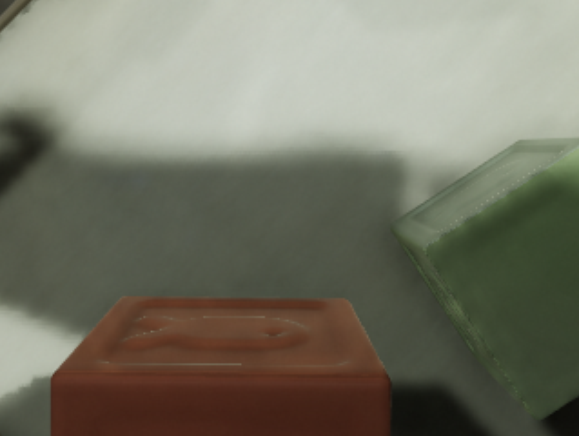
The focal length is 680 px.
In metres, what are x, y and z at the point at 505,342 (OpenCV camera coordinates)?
(0.054, 0.031, 0.177)

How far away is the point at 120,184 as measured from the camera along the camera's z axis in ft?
0.730

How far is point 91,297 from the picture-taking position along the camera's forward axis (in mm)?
226

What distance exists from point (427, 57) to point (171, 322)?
5.19 inches

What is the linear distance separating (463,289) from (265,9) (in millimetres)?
109

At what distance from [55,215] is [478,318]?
13.6cm

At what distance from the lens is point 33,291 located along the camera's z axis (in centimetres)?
22.5

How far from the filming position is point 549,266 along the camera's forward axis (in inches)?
6.90

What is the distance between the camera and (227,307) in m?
0.152

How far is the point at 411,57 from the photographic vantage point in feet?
0.724

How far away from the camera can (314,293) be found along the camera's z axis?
0.747ft

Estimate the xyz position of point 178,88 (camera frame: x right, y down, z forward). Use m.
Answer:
(-0.037, -0.043, 0.220)

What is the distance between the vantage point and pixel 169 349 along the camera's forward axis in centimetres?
12.2

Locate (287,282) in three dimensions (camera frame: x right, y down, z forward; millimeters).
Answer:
(-1, 21, 227)

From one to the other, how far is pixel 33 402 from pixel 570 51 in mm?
212

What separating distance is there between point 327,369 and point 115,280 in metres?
0.132

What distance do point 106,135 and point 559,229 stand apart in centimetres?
14.0

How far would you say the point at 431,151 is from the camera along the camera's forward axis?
224 mm
